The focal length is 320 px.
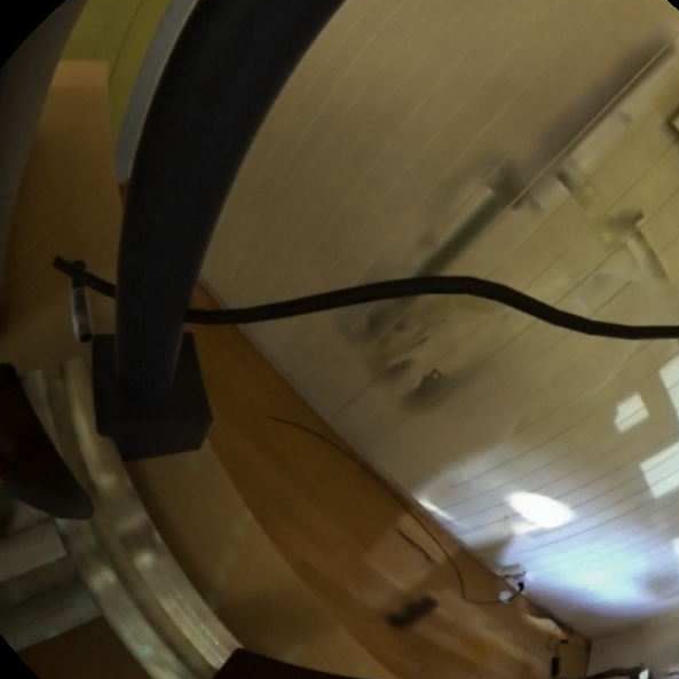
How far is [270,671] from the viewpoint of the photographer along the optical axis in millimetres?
61

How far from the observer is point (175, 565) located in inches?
3.31

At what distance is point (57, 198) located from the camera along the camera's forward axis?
0.179m

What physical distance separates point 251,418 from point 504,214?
0.972 metres

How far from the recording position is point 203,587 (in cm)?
10.6

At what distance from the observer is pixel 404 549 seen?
986mm

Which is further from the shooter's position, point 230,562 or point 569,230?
point 569,230

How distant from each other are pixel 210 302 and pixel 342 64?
1.004 metres

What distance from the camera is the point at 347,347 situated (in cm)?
101.3

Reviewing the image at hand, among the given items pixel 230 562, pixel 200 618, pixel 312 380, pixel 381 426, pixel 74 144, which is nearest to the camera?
pixel 200 618

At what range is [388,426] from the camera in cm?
105.3

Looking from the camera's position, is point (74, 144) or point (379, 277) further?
point (379, 277)

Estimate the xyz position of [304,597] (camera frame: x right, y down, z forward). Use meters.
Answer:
(-0.021, 0.130, 0.124)

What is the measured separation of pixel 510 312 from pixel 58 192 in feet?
2.782

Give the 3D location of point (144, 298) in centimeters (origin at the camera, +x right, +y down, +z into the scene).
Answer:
(-5.2, -1.1, 7.4)

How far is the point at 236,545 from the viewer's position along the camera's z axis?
5.02 inches

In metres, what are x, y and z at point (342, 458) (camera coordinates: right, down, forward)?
(0.008, 0.442, 1.128)

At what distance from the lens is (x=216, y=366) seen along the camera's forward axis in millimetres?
1092

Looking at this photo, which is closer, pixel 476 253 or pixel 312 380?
pixel 476 253

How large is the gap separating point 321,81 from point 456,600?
1861 mm

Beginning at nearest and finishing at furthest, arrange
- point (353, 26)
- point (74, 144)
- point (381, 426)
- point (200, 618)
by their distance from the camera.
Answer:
point (200, 618)
point (74, 144)
point (353, 26)
point (381, 426)

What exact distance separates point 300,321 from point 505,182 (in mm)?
756

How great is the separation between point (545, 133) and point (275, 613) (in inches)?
33.62
